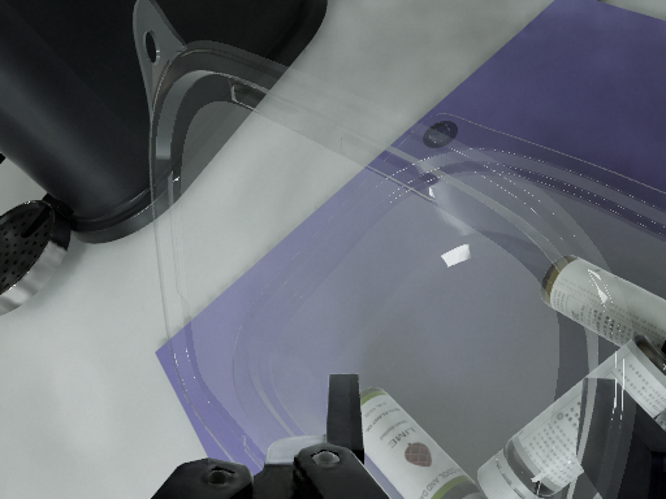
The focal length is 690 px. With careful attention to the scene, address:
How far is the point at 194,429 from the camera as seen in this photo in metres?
0.355

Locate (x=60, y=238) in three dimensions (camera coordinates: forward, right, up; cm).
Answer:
(46.9, -18.5, 0.7)

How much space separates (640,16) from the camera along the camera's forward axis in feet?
1.239

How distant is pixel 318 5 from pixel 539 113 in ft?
0.754

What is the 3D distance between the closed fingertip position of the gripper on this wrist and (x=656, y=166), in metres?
0.204

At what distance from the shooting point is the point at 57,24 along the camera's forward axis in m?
0.404

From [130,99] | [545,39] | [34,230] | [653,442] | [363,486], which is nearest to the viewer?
[363,486]

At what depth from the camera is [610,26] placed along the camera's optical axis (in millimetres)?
384

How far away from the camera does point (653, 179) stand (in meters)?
0.316

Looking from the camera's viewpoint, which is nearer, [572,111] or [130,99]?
[572,111]

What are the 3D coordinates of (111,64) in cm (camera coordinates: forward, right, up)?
(43.3, -13.9, 11.6)

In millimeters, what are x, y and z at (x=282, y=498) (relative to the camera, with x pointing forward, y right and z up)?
(118, -9, -43)

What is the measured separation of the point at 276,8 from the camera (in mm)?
507

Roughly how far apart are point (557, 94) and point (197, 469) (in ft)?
1.046

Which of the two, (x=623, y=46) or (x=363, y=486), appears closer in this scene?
(x=363, y=486)

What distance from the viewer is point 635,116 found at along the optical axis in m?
0.341

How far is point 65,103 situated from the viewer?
1.384 feet

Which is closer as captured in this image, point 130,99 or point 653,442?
point 653,442

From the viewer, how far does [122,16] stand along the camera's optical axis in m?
0.429

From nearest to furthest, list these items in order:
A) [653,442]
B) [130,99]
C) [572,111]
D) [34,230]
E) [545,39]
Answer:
[653,442]
[572,111]
[545,39]
[130,99]
[34,230]

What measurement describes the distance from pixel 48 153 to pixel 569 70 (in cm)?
31.9

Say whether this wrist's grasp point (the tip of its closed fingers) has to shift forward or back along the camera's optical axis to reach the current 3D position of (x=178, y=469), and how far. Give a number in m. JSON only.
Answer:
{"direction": "back", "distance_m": 0.054}

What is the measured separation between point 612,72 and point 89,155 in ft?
1.041

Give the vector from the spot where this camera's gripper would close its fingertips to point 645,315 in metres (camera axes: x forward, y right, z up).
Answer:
(0.080, 0.081, 0.015)

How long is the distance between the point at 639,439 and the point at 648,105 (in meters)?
0.253

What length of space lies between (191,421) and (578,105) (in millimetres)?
260

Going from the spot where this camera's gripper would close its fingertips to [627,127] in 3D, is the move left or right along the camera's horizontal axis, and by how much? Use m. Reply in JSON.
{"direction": "right", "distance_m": 0.112}
